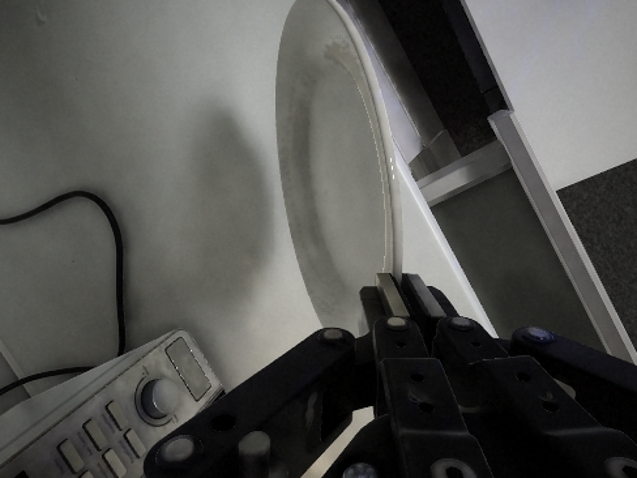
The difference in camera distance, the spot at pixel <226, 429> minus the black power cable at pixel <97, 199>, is -34.3 cm.
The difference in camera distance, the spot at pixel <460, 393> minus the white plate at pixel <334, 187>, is -14.9 cm.
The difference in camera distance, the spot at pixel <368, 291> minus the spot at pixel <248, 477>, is 7.5 cm.
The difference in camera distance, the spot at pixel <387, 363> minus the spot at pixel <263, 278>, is -31.7 cm.
